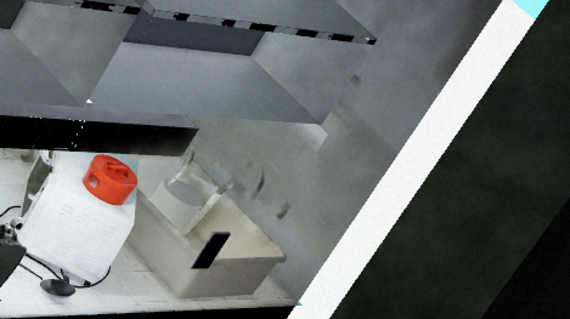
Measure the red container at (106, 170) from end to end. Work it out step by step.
Real size: about 11.5 cm
Endpoints: (88, 167), (131, 192)
Size in the image = sqrt((131 - 88)^2 + (192 - 167)^2) = 50 px
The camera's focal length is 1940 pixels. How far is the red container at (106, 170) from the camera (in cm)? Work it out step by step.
Depth = focal length * real size / size in the image = 1940 * 11.5 / 50 = 446.2 cm
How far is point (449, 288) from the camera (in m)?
4.74
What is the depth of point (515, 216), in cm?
460.9
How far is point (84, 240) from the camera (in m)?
4.47
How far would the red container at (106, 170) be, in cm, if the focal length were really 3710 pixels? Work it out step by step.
Depth = focal length * real size / size in the image = 3710 * 11.5 / 50 = 853.3 cm
